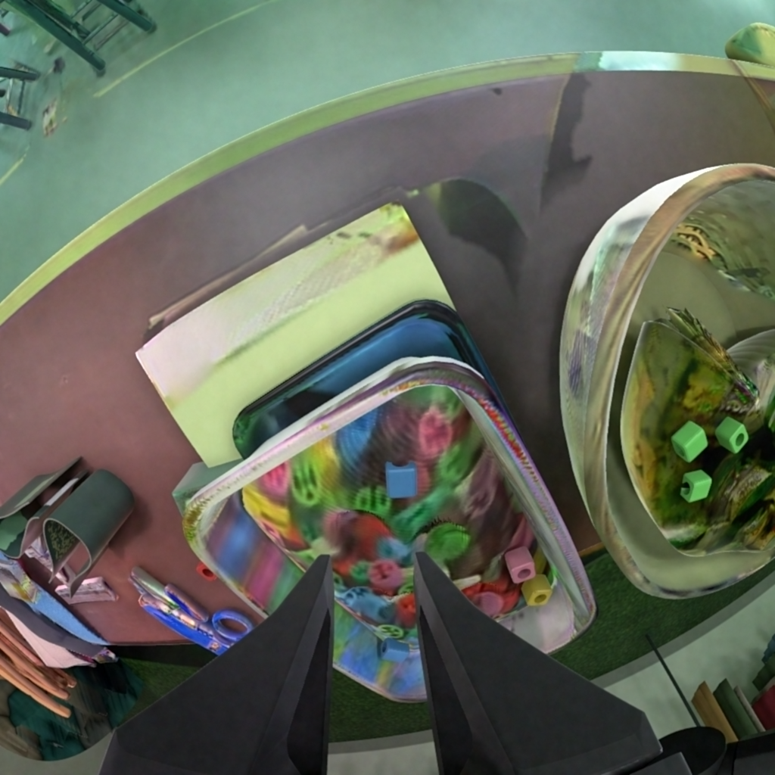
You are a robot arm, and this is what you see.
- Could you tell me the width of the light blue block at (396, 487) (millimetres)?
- 11 mm
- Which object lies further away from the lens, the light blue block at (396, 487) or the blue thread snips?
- the blue thread snips
